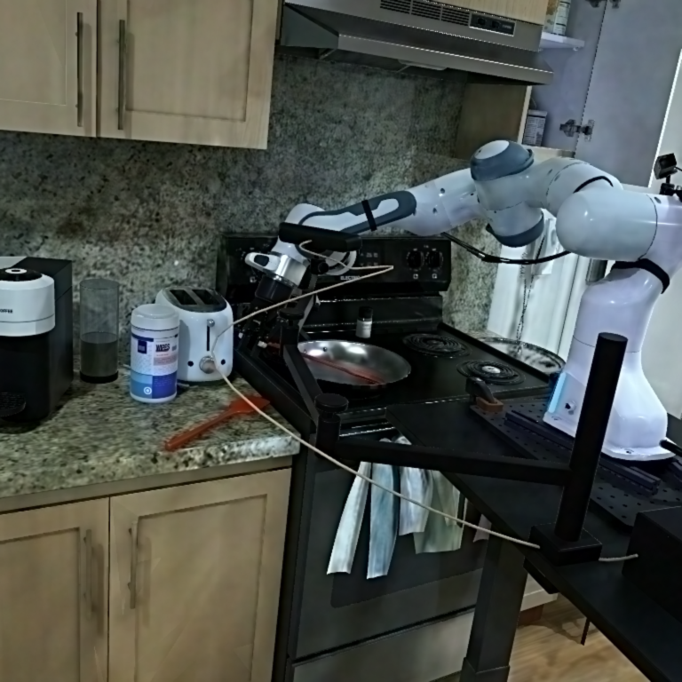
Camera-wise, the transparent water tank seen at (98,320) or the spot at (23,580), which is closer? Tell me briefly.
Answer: That would be the spot at (23,580).
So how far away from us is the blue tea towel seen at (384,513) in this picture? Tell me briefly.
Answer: Its depth is about 1.57 m.
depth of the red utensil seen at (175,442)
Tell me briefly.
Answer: Around 1.45 m.
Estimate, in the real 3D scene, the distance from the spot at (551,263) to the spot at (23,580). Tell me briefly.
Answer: It comes to 1.93 m.
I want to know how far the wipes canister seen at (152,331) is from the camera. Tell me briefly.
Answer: It's about 1.60 m away.
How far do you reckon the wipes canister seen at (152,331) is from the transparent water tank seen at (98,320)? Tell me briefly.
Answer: Straight line: 0.17 m.
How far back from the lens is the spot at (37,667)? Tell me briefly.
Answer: 1.49 m.
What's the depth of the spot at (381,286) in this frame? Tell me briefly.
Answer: Approximately 2.18 m.
